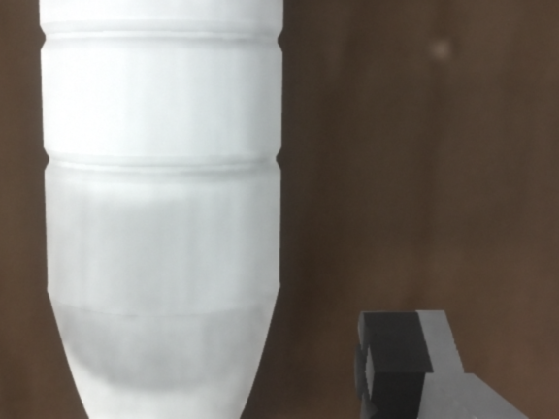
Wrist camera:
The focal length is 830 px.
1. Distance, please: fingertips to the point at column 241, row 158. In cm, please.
about 3.8 centimeters
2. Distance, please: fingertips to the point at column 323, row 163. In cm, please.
about 7.3 centimeters
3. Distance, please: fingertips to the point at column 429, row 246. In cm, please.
about 8.6 centimeters
